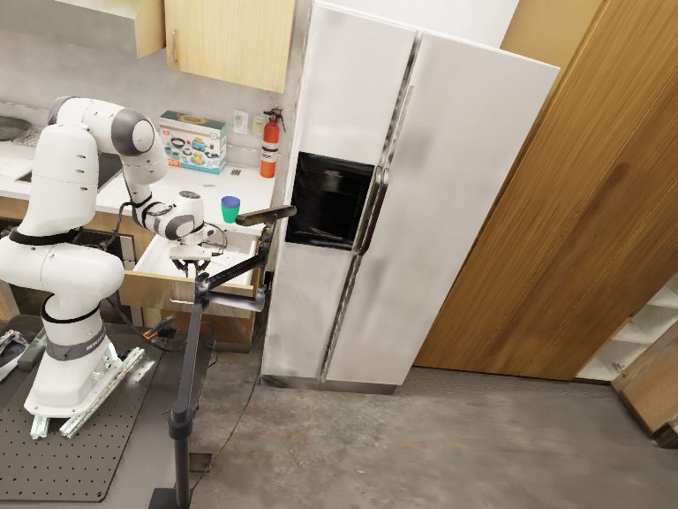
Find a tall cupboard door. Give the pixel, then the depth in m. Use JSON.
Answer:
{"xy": [521, 341], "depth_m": 2.134}

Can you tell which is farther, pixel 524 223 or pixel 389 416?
pixel 389 416

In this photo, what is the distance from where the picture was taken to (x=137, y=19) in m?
1.139

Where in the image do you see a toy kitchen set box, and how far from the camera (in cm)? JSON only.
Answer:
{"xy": [199, 148], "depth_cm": 178.4}

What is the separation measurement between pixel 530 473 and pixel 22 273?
2256 millimetres

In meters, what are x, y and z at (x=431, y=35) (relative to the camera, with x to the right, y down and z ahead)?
(0.264, -0.624, 1.034)

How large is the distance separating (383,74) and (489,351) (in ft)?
5.697

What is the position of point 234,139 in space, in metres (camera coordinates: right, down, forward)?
(-0.563, -0.621, 1.950)

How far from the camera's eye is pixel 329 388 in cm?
197.7

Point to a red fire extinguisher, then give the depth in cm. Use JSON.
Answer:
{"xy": [271, 131], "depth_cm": 181.6}

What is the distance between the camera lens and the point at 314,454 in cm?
170.0

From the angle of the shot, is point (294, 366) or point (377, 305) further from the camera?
point (294, 366)

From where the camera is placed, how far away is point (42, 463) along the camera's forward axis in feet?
2.676

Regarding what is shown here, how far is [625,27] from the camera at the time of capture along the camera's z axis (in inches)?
47.73

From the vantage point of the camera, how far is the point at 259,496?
1.514 metres

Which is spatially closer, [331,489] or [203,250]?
[203,250]

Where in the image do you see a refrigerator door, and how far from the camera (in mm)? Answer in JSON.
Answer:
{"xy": [308, 305], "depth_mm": 1602}

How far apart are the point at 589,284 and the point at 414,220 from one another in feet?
3.874

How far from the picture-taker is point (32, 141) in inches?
67.89

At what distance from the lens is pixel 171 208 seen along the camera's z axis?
112.2cm

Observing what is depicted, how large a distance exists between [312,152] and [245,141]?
2.960 feet
